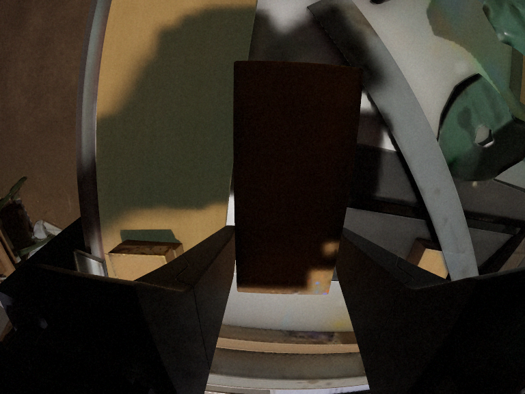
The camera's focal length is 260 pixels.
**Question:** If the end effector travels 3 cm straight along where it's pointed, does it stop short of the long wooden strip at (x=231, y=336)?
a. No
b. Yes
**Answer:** b. Yes

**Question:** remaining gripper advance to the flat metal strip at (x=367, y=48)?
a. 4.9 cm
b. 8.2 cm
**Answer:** b. 8.2 cm

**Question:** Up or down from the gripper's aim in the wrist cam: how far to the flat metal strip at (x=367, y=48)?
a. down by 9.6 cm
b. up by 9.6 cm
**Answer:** b. up by 9.6 cm

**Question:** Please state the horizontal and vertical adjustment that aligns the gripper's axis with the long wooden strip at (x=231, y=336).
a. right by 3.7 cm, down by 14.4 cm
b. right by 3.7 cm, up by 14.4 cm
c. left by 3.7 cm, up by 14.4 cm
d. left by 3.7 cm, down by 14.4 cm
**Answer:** d. left by 3.7 cm, down by 14.4 cm

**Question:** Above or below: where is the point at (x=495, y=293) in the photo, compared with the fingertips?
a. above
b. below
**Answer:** b. below

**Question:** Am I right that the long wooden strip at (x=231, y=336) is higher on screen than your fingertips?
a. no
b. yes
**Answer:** a. no

